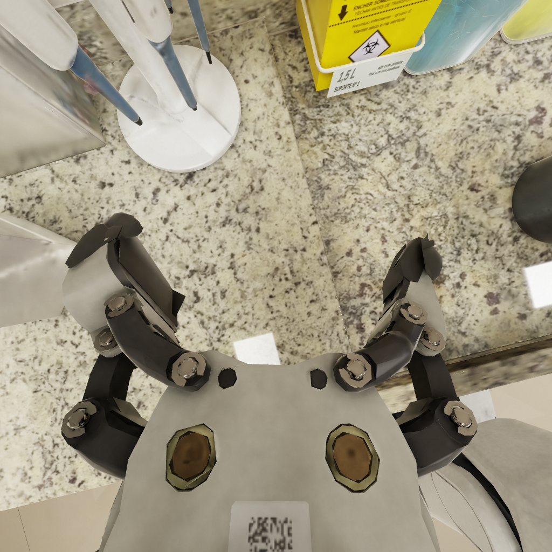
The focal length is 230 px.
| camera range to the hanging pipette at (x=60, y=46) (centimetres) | 14 |
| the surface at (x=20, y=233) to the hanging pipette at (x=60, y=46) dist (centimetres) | 20 |
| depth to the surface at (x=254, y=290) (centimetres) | 31 |
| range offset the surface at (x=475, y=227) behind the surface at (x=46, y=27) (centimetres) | 19 |
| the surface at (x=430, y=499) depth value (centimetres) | 57 |
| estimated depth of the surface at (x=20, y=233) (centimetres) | 25 |
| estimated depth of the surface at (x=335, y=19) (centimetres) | 22 |
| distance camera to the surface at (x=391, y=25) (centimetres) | 24 |
